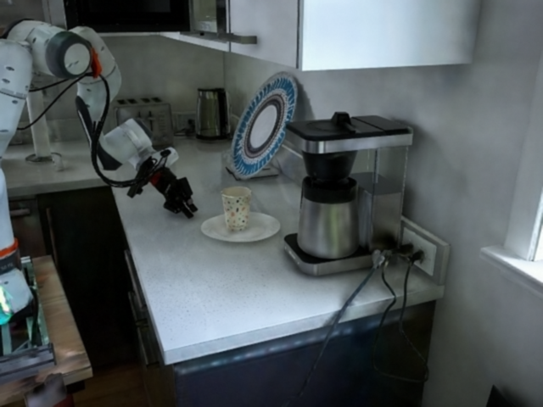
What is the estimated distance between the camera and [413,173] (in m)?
1.21

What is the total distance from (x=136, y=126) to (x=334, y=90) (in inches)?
23.76

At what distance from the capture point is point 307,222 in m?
1.18

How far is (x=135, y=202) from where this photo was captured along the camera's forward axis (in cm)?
164.5

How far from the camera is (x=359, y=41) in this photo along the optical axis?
885 millimetres

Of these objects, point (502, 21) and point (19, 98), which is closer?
point (502, 21)

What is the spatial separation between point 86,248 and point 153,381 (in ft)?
2.37

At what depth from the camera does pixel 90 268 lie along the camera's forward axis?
2.01 meters

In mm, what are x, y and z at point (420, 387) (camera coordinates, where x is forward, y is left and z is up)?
(1282, -384, -473)

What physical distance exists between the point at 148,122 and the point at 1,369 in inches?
54.89

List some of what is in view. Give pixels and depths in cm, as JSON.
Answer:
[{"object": "white plate", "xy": [261, 226], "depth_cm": 145.7}, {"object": "paper towel holder", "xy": [37, 127], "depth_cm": 204.9}, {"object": "speckled paper cup", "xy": [232, 201], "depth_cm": 138.1}, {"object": "steel coffee carafe", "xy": [334, 203], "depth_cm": 114.6}, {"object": "kettle", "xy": [209, 97], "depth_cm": 229.5}, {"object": "blue patterned round platter", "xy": [251, 147], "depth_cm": 188.8}]

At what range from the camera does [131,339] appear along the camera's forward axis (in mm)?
2187

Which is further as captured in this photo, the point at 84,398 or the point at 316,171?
the point at 84,398

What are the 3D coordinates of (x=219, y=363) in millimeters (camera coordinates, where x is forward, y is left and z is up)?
(1015, 106, -326)

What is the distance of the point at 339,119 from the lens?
1164mm

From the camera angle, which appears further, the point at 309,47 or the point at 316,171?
the point at 316,171

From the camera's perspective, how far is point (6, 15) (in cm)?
214.6

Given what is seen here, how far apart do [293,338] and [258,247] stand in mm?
331
